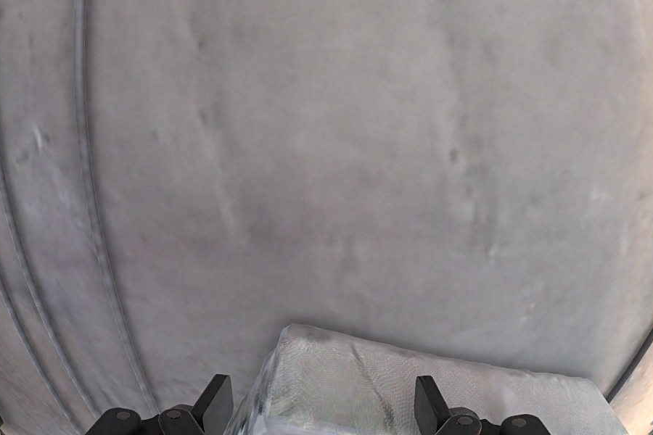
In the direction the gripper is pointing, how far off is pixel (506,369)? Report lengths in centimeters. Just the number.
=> 4.8
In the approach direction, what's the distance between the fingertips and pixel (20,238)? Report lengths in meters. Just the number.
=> 0.027
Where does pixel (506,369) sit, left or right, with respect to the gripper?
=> right
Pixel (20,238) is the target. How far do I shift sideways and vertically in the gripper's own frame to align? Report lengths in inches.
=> left: 8.4, up: 2.2
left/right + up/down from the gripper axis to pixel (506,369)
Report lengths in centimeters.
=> right: 11.7, down: 2.7
